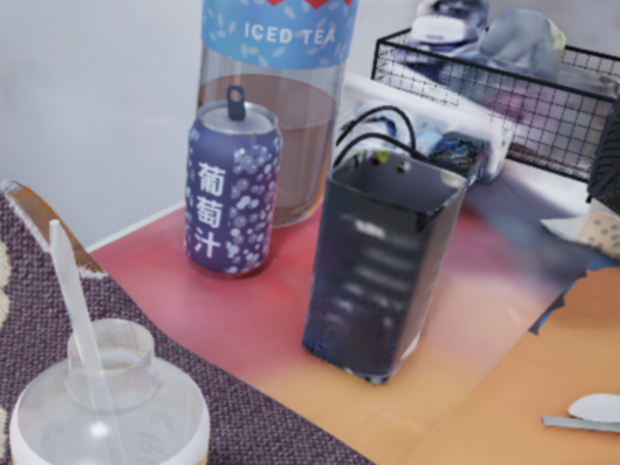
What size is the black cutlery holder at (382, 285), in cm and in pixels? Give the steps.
Actual size ~ 13.6 cm
Edges: (336, 366), (404, 156)
Apparent size = sqrt((404 - 336)**2 + (366 - 156)**2) = 221 px
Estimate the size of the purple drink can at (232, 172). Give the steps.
Actual size ~ 13.2 cm
Edges: (227, 276), (238, 85)
Apparent size = sqrt((238 - 227)**2 + (276 - 85)**2) = 191 px
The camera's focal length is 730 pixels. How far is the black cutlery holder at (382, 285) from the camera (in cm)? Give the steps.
Distance = focal length * actual size / apparent size = 730 * 13.6 / 221 = 44.9 cm
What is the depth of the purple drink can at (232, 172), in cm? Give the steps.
Distance = focal length * actual size / apparent size = 730 * 13.2 / 191 = 50.5 cm
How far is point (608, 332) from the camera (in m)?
0.53
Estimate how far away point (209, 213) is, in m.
0.50
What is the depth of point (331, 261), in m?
0.43
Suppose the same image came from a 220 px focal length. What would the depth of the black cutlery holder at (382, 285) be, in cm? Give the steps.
Distance = focal length * actual size / apparent size = 220 * 13.6 / 221 = 13.5 cm
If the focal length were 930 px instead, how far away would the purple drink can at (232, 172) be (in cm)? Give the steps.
Distance = focal length * actual size / apparent size = 930 * 13.2 / 191 = 64.3 cm
